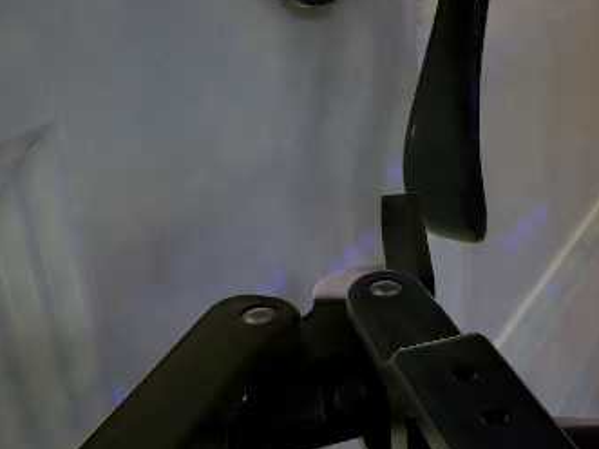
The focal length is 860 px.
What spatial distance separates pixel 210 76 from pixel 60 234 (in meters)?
0.059

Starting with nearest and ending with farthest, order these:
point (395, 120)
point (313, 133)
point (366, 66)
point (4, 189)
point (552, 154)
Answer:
point (4, 189)
point (313, 133)
point (366, 66)
point (395, 120)
point (552, 154)

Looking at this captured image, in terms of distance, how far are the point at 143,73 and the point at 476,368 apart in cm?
13.0

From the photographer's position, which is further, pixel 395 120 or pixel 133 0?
pixel 395 120

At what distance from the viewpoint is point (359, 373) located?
0.121 metres

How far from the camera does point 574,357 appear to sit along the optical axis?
648 millimetres

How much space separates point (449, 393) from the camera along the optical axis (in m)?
0.092

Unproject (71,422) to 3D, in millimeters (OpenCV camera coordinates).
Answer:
(-54, 47, 207)

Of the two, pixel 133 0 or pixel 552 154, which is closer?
pixel 133 0

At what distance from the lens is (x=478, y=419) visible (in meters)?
0.087

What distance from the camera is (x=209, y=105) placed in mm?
224

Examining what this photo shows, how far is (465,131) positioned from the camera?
225 millimetres

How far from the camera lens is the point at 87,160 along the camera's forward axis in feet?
0.629

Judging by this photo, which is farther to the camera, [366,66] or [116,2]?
[366,66]

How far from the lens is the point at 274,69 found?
9.66 inches

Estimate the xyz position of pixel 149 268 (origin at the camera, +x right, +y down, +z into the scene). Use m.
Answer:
(-0.037, 0.011, 0.214)

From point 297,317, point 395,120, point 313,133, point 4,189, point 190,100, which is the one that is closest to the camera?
point 297,317

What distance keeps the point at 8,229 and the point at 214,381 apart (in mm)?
96

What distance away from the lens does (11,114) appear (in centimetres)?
17.3

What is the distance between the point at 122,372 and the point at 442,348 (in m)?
0.128

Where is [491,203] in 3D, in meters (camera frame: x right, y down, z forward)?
(0.096, -0.010, 0.423)

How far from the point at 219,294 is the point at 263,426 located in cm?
11.8

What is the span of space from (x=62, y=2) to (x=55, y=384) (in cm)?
8.5
